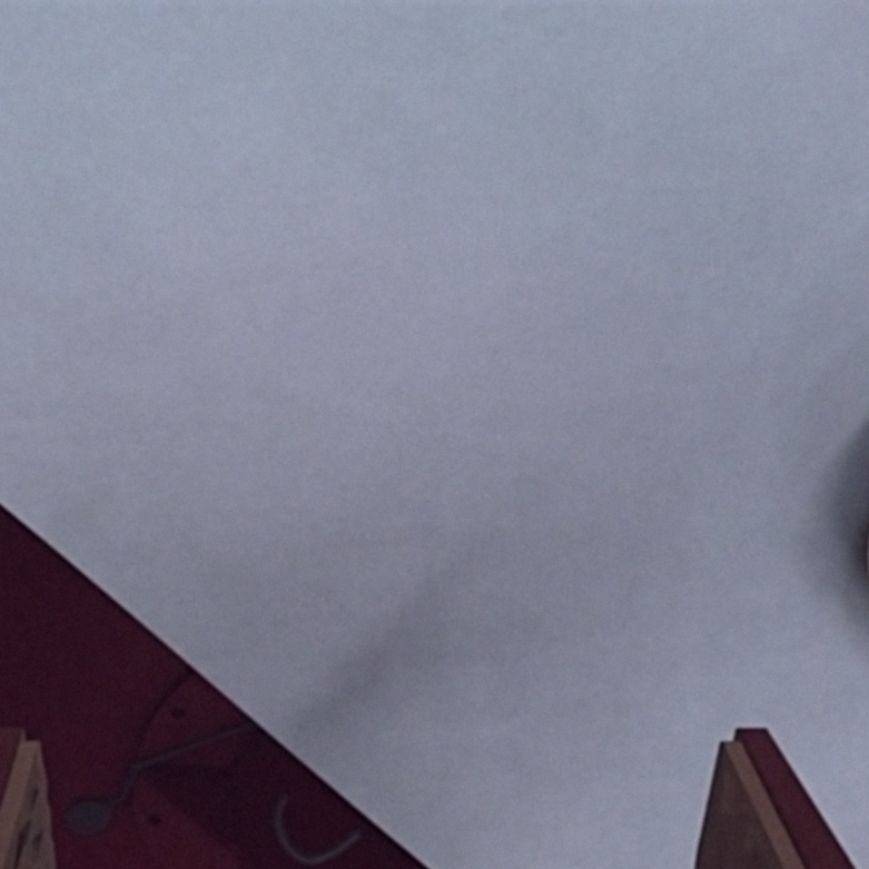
- the point at (505, 100) lateral side relative to the gripper: right
- tool tip to the point at (382, 183) along axis: 93 mm
- forward distance from the gripper tips along the tool axis to the point at (505, 100): 96 mm
- horizontal and vertical end effector correction for the point at (382, 183): 5 mm right, 50 mm up
- the point at (505, 100) vertical misalignment, end effector frame: 63 mm up
